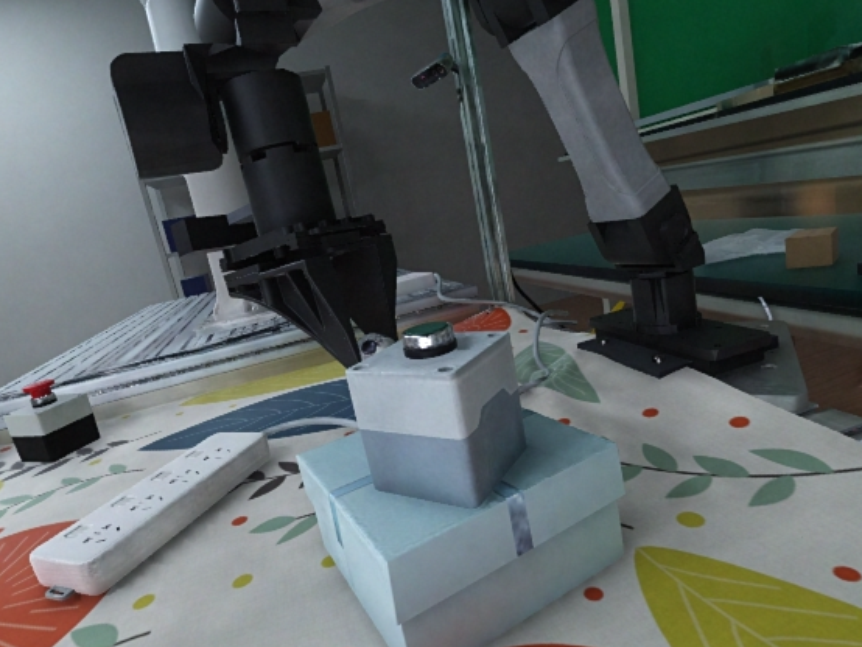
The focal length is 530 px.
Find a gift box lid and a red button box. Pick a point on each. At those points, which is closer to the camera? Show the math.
Gift box lid: pixel (388, 546), depth ≈ 24.6 cm
Red button box: pixel (47, 442), depth ≈ 67.2 cm
Comparison: 24.6 < 67.2
Closer to the camera: gift box lid
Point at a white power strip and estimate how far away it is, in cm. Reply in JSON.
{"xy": [196, 476], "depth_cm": 47.2}
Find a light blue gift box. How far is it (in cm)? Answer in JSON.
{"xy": [466, 616], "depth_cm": 26.3}
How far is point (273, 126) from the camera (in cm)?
34.3
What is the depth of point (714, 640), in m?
0.248
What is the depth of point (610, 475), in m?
0.295
